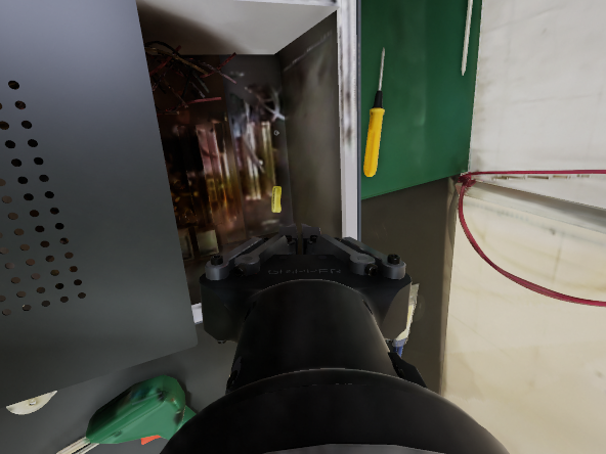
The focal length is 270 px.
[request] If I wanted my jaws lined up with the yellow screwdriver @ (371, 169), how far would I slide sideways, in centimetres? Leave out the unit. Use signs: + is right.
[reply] 11.2
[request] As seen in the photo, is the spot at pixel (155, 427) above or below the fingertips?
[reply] below
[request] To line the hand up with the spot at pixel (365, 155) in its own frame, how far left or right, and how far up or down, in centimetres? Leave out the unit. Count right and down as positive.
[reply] [10.5, -4.9]
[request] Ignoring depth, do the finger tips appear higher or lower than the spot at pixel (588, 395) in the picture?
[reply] higher
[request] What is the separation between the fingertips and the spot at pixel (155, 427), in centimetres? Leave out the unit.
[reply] 34.8
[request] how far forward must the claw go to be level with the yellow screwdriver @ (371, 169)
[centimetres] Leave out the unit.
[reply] 17.4
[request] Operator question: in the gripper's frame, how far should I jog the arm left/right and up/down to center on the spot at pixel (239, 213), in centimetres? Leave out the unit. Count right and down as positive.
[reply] [-6.9, 1.6]
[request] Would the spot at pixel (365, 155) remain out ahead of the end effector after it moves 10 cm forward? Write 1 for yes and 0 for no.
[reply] 1
